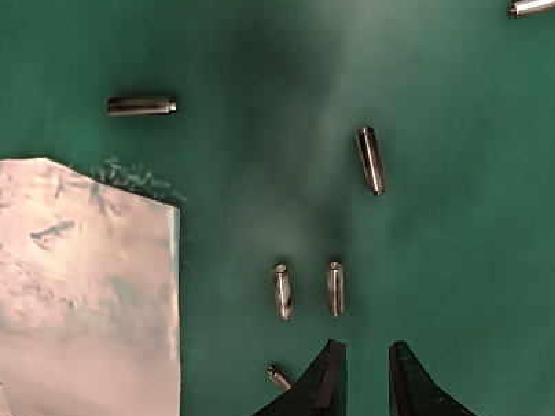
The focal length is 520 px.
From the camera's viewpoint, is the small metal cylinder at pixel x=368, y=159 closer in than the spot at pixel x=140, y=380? yes
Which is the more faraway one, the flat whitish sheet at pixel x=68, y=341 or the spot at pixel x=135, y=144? flat whitish sheet at pixel x=68, y=341
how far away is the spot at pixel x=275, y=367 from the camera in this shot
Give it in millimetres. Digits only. 196
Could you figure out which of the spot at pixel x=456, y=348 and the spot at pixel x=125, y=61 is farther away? spot at pixel x=456, y=348
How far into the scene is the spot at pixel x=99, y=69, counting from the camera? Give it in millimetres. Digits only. 145
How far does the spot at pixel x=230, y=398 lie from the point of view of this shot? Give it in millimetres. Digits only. 211
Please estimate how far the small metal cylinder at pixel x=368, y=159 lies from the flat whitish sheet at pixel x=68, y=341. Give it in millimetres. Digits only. 140
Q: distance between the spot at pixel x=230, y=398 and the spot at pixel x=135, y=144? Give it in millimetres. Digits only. 115
